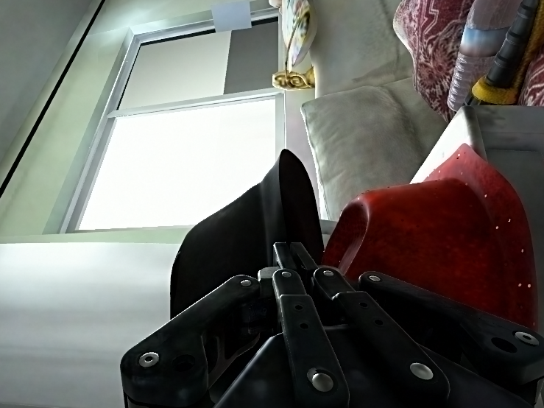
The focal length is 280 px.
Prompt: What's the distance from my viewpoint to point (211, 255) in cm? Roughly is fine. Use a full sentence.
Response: Looking through the camera, point (211, 255) is about 23 centimeters away.

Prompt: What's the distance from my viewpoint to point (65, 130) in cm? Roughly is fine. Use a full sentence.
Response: Looking through the camera, point (65, 130) is about 142 centimeters away.

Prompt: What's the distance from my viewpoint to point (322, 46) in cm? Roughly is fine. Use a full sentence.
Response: Looking through the camera, point (322, 46) is about 99 centimeters away.

